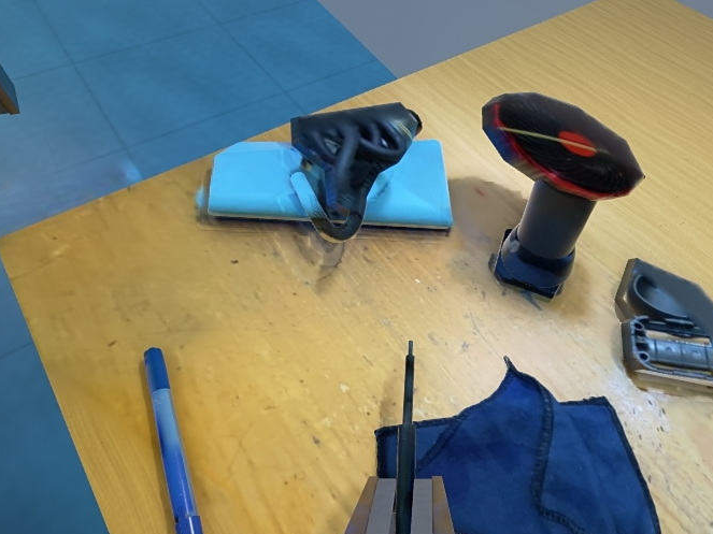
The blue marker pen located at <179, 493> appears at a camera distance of 0.24 m.
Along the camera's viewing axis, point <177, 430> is 0.26 m out.
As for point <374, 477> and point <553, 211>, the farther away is point <553, 211>.
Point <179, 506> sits 0.23 m from the camera.
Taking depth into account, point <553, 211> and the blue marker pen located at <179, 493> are 0.24 m apart.
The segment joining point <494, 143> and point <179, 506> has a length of 0.25 m.
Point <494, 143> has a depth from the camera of 0.27 m.
